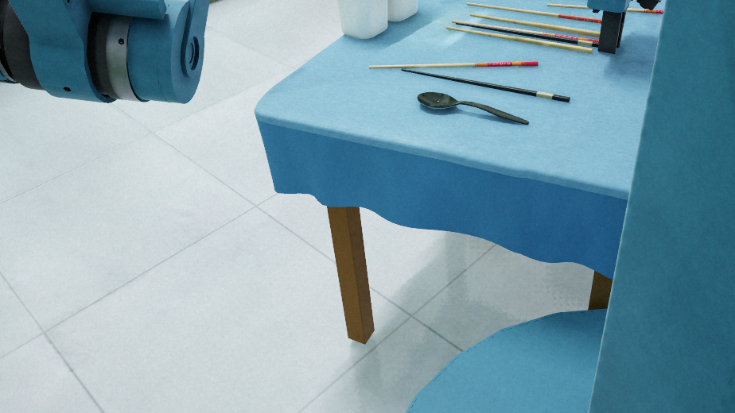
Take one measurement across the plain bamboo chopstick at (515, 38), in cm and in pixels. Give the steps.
Real size ≈ 22.3 cm
Opposite edges: (446, 27), (592, 51)
Apparent size = √((592 - 446)² + (51 - 27)²) = 148 px
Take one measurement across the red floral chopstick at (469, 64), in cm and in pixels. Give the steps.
Real size ≈ 23.2 cm
Opposite edges: (369, 67), (538, 63)
Apparent size = √((538 - 369)² + (67 - 63)²) = 169 px
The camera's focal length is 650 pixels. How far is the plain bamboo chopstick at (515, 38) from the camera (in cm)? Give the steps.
Depth = focal length × real size / apparent size = 650 × 22.3 / 148 = 97.9 cm
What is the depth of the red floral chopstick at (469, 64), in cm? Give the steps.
Depth = focal length × real size / apparent size = 650 × 23.2 / 169 = 89.2 cm
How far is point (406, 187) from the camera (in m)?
0.787
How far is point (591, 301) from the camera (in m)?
0.826
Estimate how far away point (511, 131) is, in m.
0.754
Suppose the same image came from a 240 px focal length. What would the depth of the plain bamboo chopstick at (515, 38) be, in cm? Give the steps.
Depth = focal length × real size / apparent size = 240 × 22.3 / 148 = 36.2 cm
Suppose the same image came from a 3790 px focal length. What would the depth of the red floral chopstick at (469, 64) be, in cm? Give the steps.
Depth = focal length × real size / apparent size = 3790 × 23.2 / 169 = 520.3 cm
